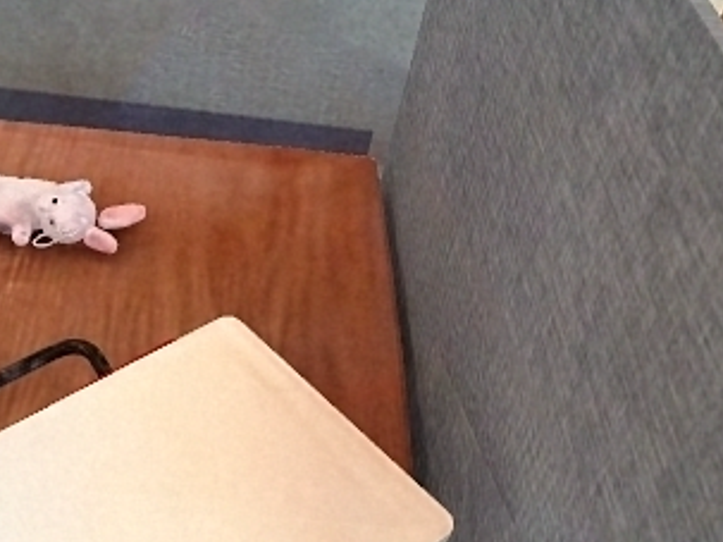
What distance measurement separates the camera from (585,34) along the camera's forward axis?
406mm

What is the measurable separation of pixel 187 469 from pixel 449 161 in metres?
0.27

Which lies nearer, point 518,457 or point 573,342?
point 573,342

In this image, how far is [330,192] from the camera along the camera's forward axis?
2.373 ft

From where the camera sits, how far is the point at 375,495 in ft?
1.38

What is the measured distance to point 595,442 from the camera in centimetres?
36.3

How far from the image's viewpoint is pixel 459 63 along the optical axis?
597 millimetres

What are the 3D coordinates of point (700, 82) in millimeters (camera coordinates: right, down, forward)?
(105, -59, 310)

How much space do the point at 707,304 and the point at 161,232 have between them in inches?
17.04

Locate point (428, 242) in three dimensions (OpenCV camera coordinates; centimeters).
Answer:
(4.2, -1.8, 63.3)

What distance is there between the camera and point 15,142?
27.45 inches

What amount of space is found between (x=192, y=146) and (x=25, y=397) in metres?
0.25

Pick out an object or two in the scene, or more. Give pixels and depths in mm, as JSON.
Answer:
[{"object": "pink stuffed toy", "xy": [29, 206], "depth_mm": 616}]

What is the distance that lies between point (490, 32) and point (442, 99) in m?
0.09

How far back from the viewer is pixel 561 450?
393mm

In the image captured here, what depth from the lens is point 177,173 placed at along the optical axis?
2.317 feet
